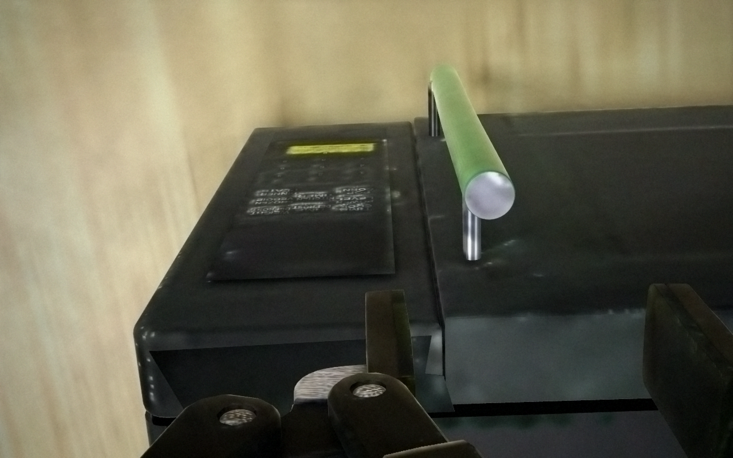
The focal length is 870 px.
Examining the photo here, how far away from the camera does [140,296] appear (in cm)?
50.7

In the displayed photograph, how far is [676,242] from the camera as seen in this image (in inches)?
10.65

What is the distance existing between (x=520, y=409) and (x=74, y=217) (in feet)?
1.09

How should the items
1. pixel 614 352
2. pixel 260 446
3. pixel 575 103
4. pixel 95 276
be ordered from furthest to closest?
1. pixel 95 276
2. pixel 575 103
3. pixel 614 352
4. pixel 260 446

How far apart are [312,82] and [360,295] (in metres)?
0.24

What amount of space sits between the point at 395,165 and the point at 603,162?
0.09m

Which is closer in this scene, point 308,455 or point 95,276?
point 308,455

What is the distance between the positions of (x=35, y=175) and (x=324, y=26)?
182 millimetres

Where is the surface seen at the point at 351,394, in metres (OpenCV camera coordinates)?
(-0.002, 0.023, 0.121)

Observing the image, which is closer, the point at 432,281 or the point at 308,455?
the point at 308,455

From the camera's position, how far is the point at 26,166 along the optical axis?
48.1cm

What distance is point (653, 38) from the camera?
1.493 feet

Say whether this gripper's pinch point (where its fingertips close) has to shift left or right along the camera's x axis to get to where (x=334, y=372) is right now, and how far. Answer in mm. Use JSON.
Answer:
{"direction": "left", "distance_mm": 36}

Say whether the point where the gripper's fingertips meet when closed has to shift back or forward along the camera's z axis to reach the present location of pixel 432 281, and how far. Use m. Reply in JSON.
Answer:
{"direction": "forward", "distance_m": 0.084}

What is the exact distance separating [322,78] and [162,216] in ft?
0.40

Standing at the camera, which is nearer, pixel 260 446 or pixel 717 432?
pixel 260 446

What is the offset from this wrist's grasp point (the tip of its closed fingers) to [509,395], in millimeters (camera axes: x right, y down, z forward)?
(8, 26, 63)

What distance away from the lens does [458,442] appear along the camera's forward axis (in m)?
0.10

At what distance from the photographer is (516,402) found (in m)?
0.24

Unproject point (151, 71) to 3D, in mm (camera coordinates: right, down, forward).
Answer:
(-115, -84, 463)

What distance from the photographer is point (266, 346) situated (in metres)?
0.23

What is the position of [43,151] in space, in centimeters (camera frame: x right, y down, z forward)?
(-17.8, -4.3, 47.8)

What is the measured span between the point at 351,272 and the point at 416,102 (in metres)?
0.23

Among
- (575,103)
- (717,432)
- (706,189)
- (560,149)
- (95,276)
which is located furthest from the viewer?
(95,276)

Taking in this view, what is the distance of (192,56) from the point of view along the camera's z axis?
46.0 centimetres

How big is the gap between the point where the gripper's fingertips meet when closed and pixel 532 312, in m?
0.06

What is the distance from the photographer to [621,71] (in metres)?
0.46
